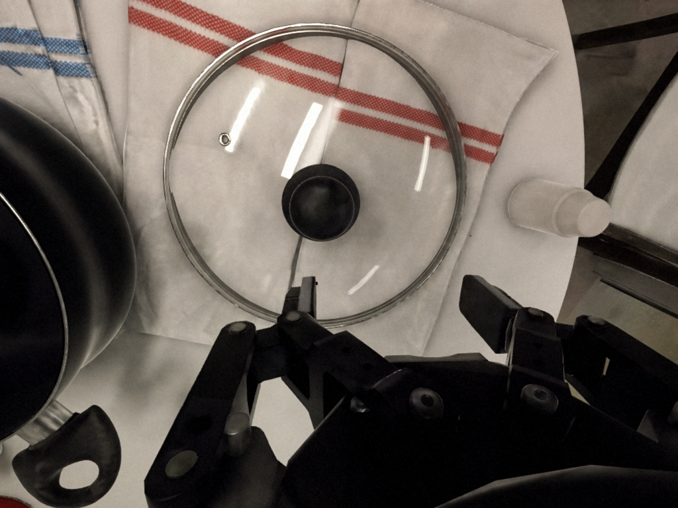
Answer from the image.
(1) What's the depth to the small white bottle at (557, 212) (inches)? Digits only.
Solution: 9.3
(2) Depth difference? pixel (655, 57) vs. the clear glass lid at (377, 161). (in inches) Digits only.
Solution: 26.3
(3) Work out how far pixel (373, 471) is from the camera's viewpoint. (in inches) Digits only.
Solution: 2.4
